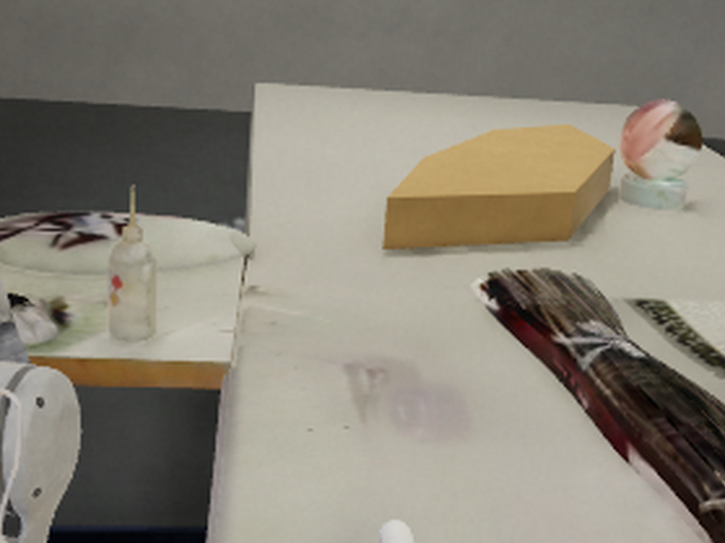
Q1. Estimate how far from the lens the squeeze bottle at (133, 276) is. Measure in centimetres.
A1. 140 cm

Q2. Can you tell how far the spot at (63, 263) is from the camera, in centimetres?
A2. 165 cm

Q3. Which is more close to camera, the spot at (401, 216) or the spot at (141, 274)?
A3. the spot at (141, 274)

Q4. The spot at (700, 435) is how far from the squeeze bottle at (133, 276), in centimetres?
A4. 71 cm

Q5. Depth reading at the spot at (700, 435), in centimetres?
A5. 117 cm

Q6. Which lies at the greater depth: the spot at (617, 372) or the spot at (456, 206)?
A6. the spot at (456, 206)

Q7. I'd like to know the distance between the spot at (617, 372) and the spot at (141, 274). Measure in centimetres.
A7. 60 cm

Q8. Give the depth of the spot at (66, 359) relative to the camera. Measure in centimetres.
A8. 137 cm

